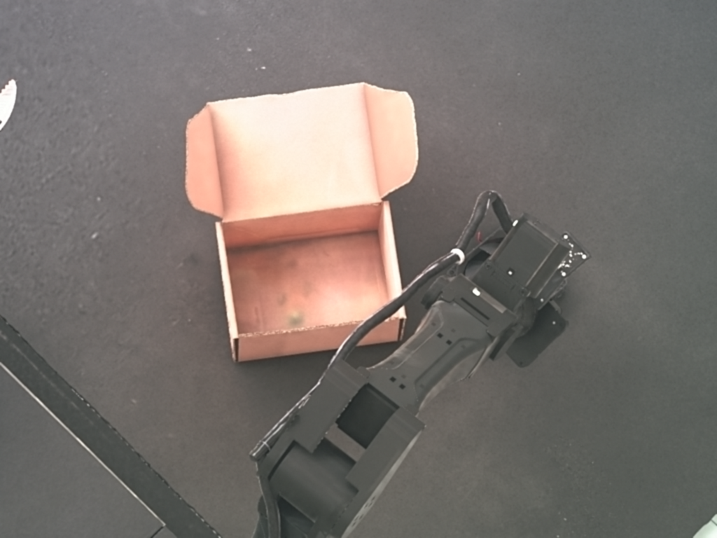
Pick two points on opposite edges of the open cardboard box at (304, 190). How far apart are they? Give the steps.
Physical size ≈ 26.2 cm
Endpoints: (292, 93), (325, 350)
Size in pixels = √((325 - 292)² + (350 - 93)²) = 259 px
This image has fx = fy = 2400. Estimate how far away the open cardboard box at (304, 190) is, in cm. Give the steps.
Depth = focal length × physical size / size in pixels = 2400 × 26.2 / 259 = 242.8 cm
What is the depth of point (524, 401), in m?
2.452
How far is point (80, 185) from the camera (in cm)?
250.7
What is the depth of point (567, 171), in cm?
253.1
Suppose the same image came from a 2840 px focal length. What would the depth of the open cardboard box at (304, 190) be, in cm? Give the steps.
Depth = focal length × physical size / size in pixels = 2840 × 26.2 / 259 = 287.3 cm
